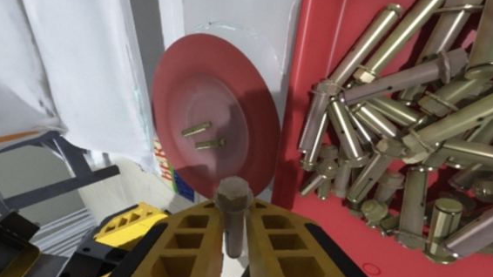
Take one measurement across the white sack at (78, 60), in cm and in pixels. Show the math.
Physical size: about 12.0 cm
Endpoints: (44, 67), (139, 49)
Apparent size = sqrt((139 - 44)^2 + (67 - 49)^2) = 97 px
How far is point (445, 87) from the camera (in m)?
0.099
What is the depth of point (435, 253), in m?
0.127
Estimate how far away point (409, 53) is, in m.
0.115
